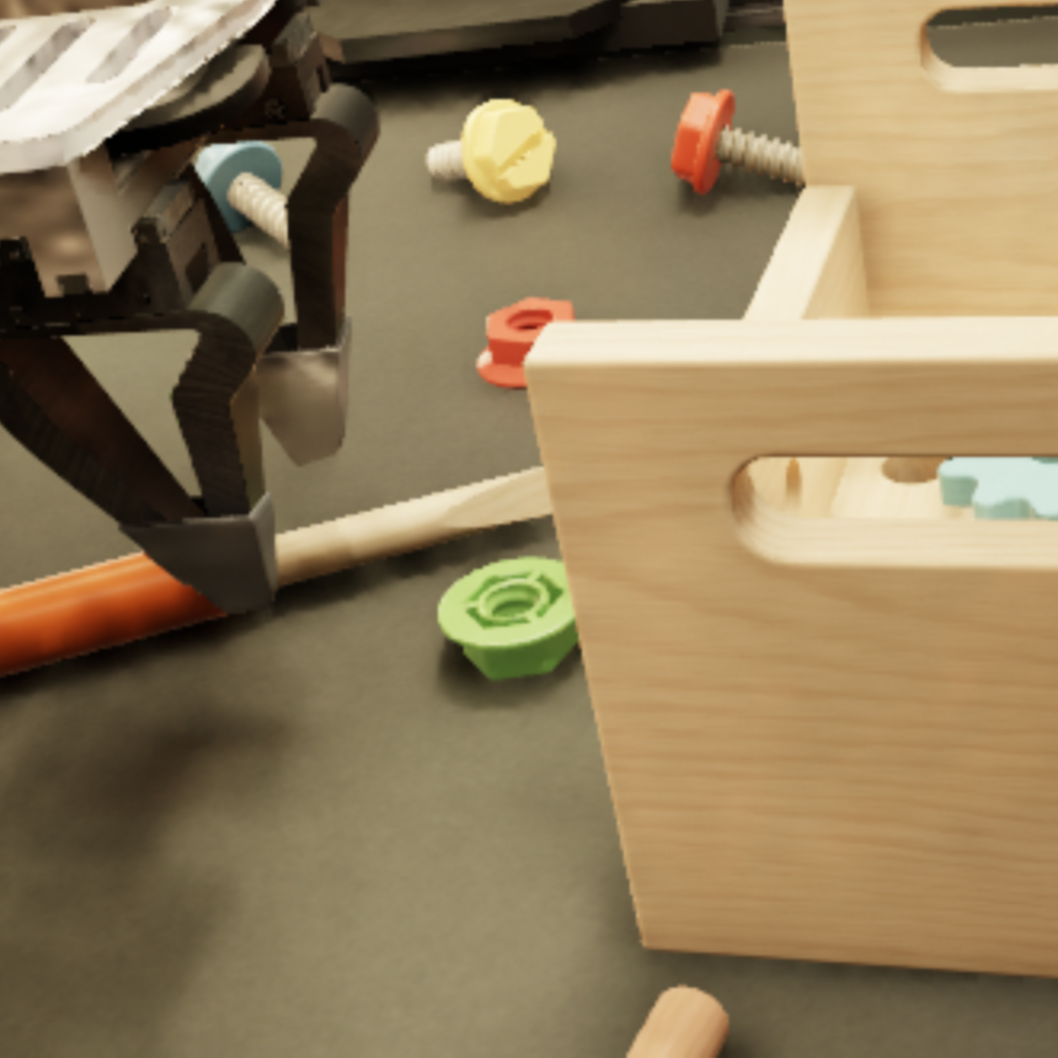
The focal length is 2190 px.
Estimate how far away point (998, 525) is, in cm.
35.2
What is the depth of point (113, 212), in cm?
34.8
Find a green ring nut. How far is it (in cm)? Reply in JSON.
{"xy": [493, 608], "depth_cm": 49.7}
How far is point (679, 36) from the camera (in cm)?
79.0
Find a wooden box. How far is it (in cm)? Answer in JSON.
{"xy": [886, 634], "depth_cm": 35.5}
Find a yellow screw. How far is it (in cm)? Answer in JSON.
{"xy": [500, 135], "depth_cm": 70.1}
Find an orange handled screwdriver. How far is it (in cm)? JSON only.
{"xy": [78, 628], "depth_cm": 51.2}
